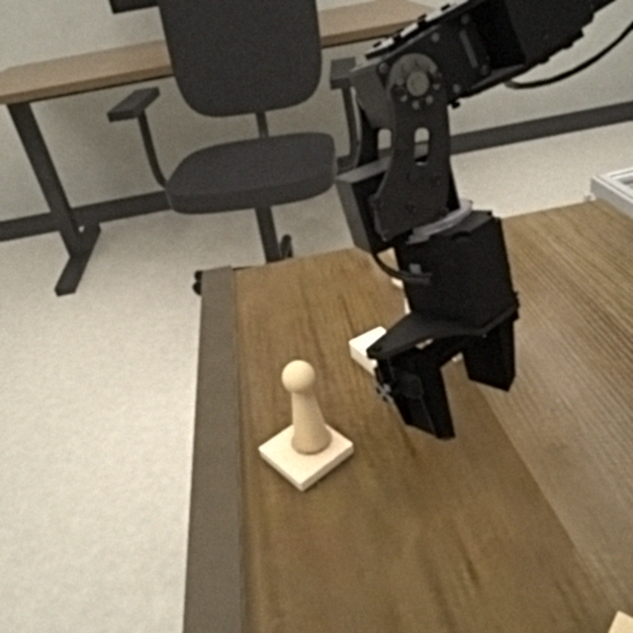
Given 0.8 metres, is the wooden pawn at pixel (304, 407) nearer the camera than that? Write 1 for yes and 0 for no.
1
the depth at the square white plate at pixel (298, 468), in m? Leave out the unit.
0.372
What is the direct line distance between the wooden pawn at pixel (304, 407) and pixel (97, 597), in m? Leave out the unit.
1.011
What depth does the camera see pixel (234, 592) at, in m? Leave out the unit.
0.310
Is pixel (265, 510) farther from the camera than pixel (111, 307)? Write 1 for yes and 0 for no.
0
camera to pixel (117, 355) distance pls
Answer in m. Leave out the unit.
1.850
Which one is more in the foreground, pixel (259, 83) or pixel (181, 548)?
pixel (181, 548)
